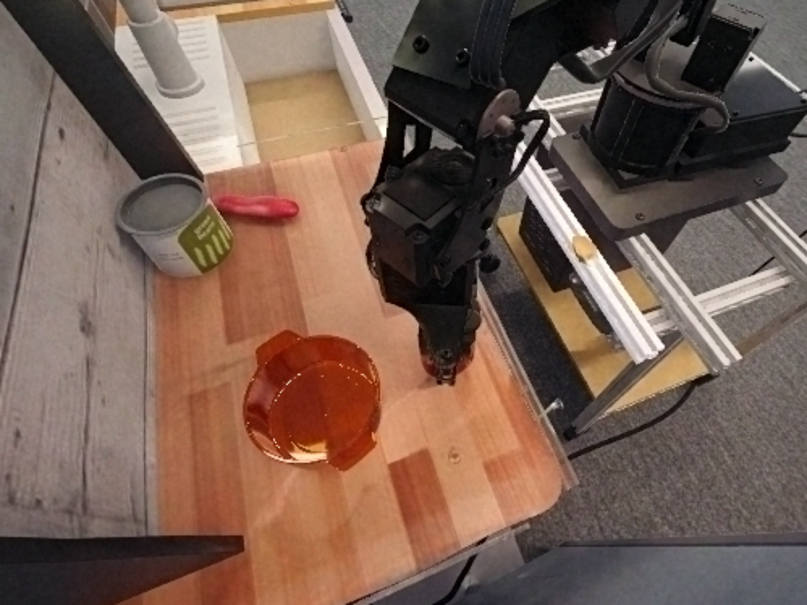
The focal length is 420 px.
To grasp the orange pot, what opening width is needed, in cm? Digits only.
8.6
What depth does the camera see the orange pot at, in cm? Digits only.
30.4
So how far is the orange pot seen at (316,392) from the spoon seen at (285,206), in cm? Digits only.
17.9
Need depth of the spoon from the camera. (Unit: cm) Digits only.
38.2
